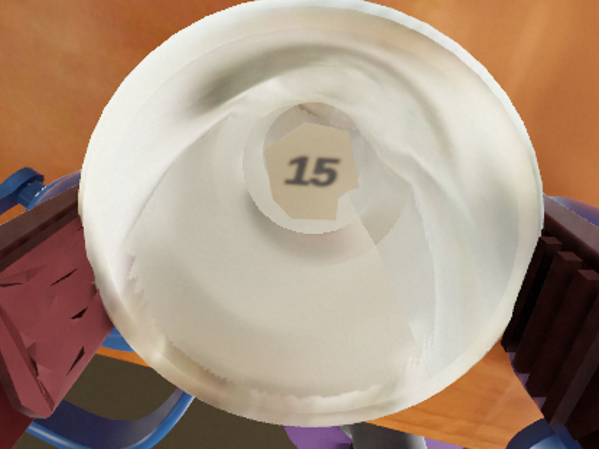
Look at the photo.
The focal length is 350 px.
**Question:** What's the length of the vector from the paper tag @ column 316, row 166 to the spot at column 137, row 237?
[A] 13 cm
[B] 29 cm
[C] 6 cm
[D] 3 cm
**Answer:** C

**Question:** Checking: how far is the paper tag @ column 316, row 166 from my camera right now?
[A] 7 cm
[B] 11 cm
**Answer:** B

**Question:** Compute the depth difference, the spot at column 296, row 215 minus the spot at column 295, row 373.
[A] 3 cm
[B] 2 cm
[C] 5 cm
**Answer:** C

**Question:** Could you estimate how far the spot at column 137, row 237 is from the camera?
[A] 4 cm
[B] 6 cm
[C] 9 cm
[D] 13 cm
**Answer:** B

